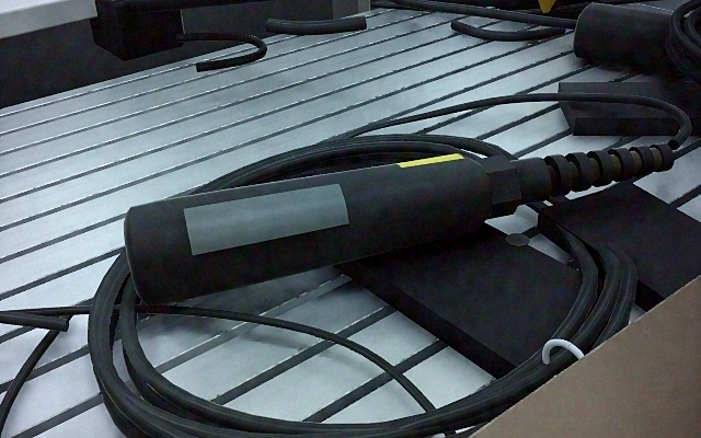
Prompt: If I drew a straight line from the surface at (172, 361) to the black cylinder seen at (338, 206), how long would it be?
Options: 56 mm | 92 mm
Response: 92 mm

Prompt: What's the depth to the black cylinder seen at (338, 206)?
Options: 173 mm | 314 mm
Response: 314 mm

Prompt: The surface at (491, 425) is how far from the camera?
Options: 69 mm | 113 mm
Response: 69 mm

Prompt: So how far away from us is the surface at (411, 21) in this picture?
Options: 1397 mm | 329 mm | 2879 mm | 678 mm
Response: 678 mm

